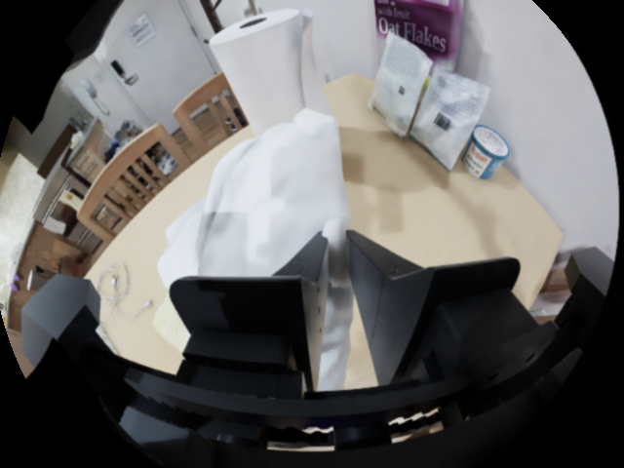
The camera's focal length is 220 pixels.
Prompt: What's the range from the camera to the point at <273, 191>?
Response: 125 millimetres

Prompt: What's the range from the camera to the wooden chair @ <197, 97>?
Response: 552 millimetres

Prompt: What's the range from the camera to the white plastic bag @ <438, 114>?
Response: 327 millimetres

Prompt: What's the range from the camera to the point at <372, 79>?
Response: 548 millimetres

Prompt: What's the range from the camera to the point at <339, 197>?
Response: 118 millimetres

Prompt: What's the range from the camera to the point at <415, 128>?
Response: 385 millimetres

